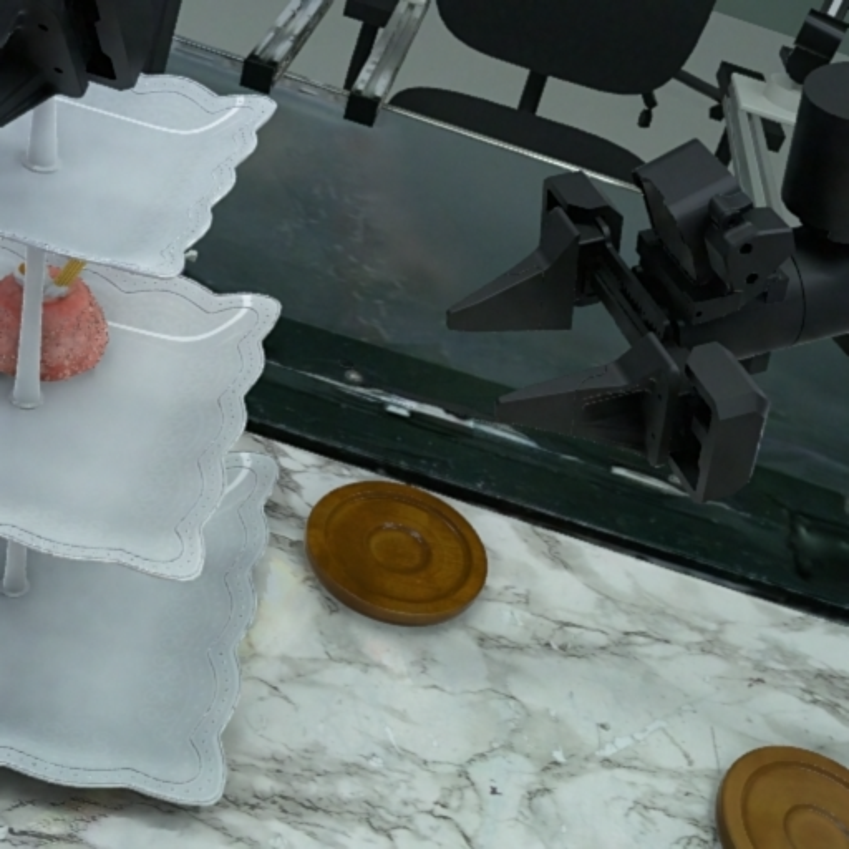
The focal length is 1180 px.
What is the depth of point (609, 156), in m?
2.021
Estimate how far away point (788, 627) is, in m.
0.758
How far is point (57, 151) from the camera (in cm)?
46.4
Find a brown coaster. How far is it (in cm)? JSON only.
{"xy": [410, 562], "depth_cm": 69.8}
